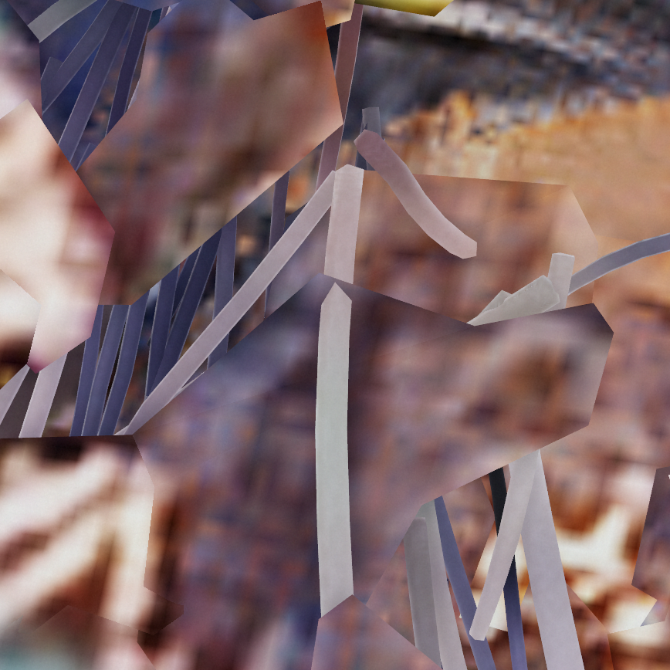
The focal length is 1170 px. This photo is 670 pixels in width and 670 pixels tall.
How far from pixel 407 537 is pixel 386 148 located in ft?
0.108

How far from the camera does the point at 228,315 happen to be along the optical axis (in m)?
0.109

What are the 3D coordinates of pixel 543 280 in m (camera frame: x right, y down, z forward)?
(0.018, -0.005, 0.099)

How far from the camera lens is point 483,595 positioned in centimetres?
10.9

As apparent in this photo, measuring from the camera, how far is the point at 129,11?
116 millimetres

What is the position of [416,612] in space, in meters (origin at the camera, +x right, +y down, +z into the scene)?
(0.007, 0.025, 0.103)

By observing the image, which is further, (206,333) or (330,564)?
(206,333)

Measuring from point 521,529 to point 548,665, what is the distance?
0.012 m

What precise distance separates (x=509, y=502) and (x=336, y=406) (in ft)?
0.075

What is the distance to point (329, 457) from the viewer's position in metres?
0.090

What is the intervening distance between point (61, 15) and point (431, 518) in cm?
5.9

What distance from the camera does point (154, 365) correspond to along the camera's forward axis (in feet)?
0.385

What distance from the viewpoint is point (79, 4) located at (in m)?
0.113

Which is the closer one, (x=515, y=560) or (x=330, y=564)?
(x=330, y=564)

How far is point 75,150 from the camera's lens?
0.117m

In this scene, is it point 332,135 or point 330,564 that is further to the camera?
point 332,135

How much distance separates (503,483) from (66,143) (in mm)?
55

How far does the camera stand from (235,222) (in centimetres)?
11.7

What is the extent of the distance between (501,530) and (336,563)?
2.4 cm

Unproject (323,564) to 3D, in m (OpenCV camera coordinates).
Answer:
(-0.001, 0.018, 0.089)

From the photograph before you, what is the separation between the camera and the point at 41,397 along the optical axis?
11.5 centimetres
